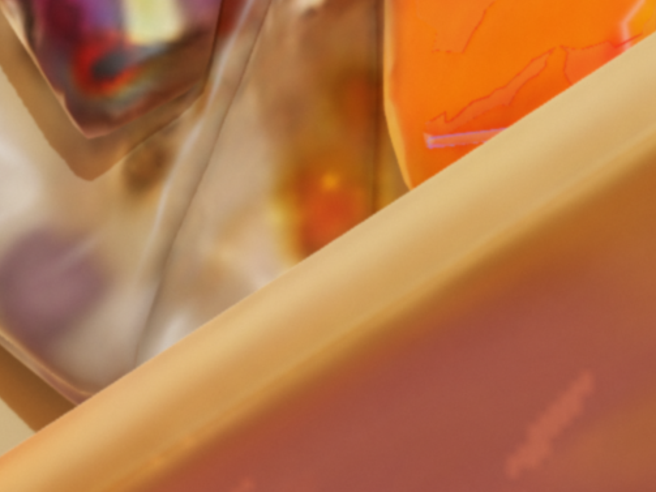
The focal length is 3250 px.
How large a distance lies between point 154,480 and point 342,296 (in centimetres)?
2.0

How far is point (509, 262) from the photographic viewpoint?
0.836 ft

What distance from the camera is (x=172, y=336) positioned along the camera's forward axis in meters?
0.41

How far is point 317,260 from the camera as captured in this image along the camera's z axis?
9.77 inches

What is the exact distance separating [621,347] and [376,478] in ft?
0.09

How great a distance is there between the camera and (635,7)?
14.19 inches

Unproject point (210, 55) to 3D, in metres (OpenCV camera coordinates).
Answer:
(-0.015, -0.025, 0.423)

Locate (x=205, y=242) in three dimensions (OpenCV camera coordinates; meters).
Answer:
(-0.015, 0.000, 0.409)

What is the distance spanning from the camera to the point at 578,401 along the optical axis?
295 mm

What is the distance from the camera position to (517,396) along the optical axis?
0.28 m

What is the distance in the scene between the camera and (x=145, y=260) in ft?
1.36

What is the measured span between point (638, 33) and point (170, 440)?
0.424ft

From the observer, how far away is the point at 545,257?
0.849 ft

